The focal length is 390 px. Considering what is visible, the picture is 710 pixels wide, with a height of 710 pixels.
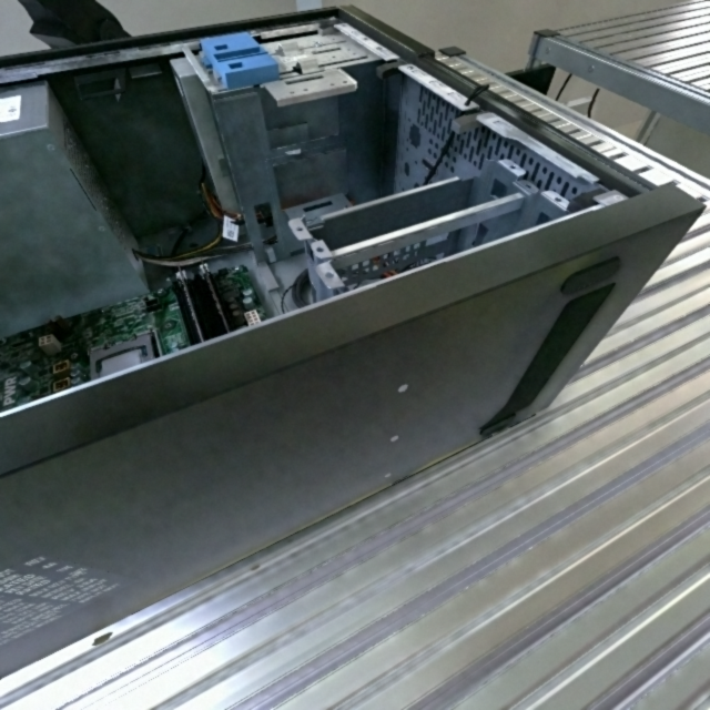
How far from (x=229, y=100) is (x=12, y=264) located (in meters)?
0.210

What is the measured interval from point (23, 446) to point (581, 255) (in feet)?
0.613

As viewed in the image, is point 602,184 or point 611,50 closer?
point 602,184

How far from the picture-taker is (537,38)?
33.06 inches

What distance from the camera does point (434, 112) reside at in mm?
273

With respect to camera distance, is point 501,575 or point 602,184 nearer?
point 602,184

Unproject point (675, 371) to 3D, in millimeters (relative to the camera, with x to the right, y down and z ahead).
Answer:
(262, 13, 319)

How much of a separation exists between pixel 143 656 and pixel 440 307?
0.247m

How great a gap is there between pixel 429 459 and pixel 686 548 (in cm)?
16.4

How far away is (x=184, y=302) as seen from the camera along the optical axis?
34.3cm

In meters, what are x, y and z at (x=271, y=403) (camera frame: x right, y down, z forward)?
(-0.027, 0.016, 0.127)

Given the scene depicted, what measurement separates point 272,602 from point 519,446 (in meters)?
0.196

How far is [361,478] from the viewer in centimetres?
22.7

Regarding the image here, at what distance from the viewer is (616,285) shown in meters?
0.181

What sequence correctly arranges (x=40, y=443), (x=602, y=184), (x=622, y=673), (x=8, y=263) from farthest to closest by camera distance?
1. (x=8, y=263)
2. (x=622, y=673)
3. (x=602, y=184)
4. (x=40, y=443)

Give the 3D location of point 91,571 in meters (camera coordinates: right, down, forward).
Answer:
(-0.109, 0.089, 0.161)

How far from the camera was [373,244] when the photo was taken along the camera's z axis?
18.0cm

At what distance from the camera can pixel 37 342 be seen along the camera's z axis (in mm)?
327

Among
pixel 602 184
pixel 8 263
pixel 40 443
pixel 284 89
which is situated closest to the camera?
pixel 40 443

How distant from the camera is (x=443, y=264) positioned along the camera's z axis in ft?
0.461

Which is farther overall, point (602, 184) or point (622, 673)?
point (622, 673)

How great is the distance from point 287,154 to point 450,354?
0.834 ft

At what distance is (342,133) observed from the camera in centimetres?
33.2
